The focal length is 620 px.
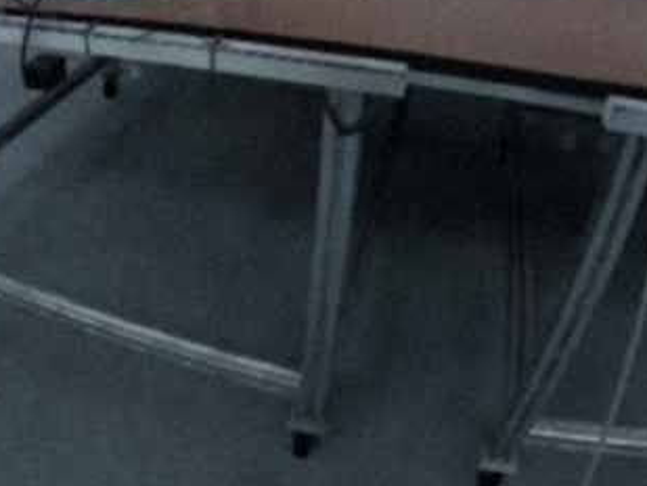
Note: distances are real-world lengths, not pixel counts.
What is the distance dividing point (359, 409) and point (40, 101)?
1.20m

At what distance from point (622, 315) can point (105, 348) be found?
112.9 centimetres

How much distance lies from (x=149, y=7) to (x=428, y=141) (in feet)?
4.49

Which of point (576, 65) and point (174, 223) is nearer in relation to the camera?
point (576, 65)

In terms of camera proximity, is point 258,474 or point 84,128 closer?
point 258,474

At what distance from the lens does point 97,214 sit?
1.51m

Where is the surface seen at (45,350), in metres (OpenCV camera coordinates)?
(-0.545, 0.237, 1.159)

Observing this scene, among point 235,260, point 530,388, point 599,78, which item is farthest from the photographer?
point 235,260

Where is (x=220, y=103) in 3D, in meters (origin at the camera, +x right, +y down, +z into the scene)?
(-0.340, -0.462, 2.007)

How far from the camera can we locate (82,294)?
1293 mm

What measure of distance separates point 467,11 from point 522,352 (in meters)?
0.61

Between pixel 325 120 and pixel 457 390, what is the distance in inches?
28.56

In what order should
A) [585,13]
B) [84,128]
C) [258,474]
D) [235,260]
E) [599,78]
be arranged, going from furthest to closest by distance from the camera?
1. [84,128]
2. [235,260]
3. [258,474]
4. [585,13]
5. [599,78]

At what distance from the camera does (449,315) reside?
133.6cm

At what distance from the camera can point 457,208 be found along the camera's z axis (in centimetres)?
163.2

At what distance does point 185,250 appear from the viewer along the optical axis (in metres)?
1.44

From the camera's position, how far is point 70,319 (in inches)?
39.93

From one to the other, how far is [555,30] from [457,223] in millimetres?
978

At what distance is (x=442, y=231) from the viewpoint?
5.103ft

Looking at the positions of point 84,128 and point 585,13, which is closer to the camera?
point 585,13

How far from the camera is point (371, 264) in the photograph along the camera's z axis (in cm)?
144.7

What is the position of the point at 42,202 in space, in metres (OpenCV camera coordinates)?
(-0.737, -0.090, 1.526)

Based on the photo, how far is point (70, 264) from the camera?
1.36m
